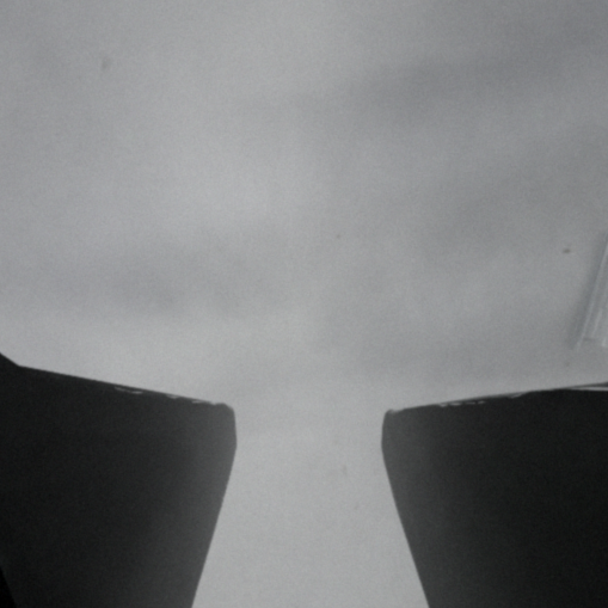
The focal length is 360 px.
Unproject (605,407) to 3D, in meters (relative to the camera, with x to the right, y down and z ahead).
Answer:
(0.020, 0.007, 0.024)

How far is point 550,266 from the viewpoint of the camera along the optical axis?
0.130m

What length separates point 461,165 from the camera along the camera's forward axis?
0.395 feet

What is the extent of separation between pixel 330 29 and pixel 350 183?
46mm

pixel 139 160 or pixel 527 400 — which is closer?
pixel 527 400

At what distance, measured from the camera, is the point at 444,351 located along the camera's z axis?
0.456 ft

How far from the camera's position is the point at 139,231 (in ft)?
0.414

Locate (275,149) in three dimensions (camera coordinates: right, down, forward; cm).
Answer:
(-1.0, -5.2, 11.9)

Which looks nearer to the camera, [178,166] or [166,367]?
[178,166]

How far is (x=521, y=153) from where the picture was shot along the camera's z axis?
0.119 meters

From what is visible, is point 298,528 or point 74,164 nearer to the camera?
point 74,164

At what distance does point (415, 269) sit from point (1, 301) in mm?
153

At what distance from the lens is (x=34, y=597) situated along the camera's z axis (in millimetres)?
23

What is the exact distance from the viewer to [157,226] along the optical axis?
12.6 cm

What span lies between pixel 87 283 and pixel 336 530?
0.483ft

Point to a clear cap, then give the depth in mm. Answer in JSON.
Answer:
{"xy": [602, 331], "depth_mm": 126}

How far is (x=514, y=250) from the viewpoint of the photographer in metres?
0.128

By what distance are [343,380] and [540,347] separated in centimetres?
7.7
